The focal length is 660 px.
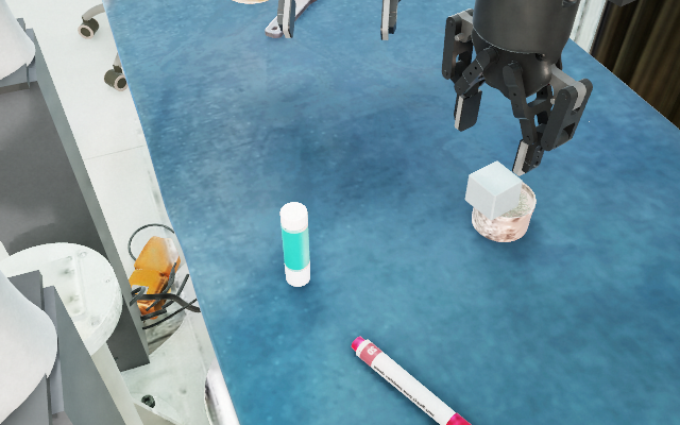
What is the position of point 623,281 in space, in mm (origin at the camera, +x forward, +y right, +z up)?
(645, 276, -67)

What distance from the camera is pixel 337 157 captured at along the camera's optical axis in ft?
2.525

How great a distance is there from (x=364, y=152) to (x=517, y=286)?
0.795ft

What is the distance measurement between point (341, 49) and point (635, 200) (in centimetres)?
43.6

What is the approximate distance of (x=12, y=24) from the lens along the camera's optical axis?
87.1 centimetres

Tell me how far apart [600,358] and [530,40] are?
0.953ft

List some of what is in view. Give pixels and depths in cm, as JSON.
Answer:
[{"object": "round pale pink tin", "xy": [482, 226], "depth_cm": 67.7}, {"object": "chair", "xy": [96, 12], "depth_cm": 223.8}, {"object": "pale cube", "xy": [490, 192], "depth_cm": 62.7}]

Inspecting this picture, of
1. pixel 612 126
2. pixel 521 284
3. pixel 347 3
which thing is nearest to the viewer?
pixel 521 284

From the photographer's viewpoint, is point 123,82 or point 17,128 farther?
point 123,82

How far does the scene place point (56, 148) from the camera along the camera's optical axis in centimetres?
96.0

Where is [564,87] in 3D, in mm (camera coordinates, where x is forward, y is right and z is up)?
(488, 165, 92)

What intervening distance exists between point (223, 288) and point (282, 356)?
97mm

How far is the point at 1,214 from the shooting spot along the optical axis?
1006mm

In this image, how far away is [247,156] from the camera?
771 mm

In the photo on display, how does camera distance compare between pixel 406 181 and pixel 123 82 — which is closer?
pixel 406 181

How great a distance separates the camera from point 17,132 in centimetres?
92.1

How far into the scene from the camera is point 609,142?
2.582 feet

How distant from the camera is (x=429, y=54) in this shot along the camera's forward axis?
3.005ft
